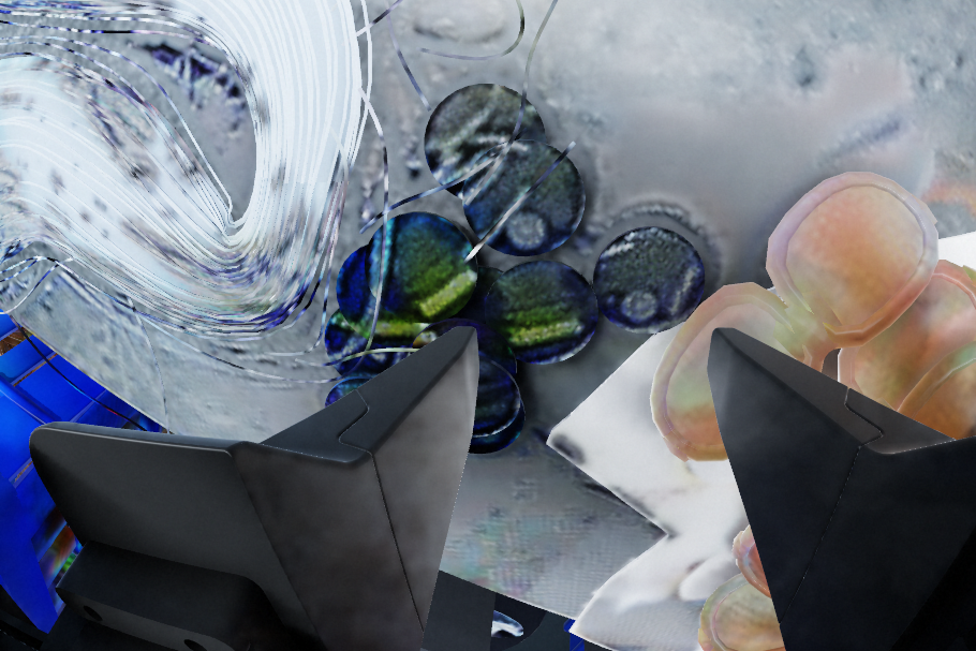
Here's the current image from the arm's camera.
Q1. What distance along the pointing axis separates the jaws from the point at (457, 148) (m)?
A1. 0.052 meters

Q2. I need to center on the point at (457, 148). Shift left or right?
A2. left

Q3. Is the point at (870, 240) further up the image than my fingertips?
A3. yes

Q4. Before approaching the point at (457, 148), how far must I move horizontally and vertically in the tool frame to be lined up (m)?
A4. left: 0.034 meters; up: 0.033 meters

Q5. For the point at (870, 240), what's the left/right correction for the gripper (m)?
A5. right: 0.077 meters

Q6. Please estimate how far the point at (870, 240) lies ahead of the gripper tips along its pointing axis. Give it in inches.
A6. 1.3 inches

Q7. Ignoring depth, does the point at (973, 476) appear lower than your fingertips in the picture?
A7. yes

